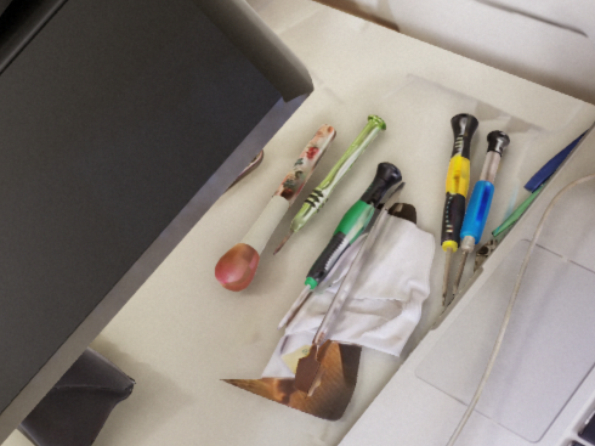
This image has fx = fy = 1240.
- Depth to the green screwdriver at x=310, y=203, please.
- Roughly 0.760 metres
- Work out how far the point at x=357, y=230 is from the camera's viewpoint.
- Roughly 0.737 metres
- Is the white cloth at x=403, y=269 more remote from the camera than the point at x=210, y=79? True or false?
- True
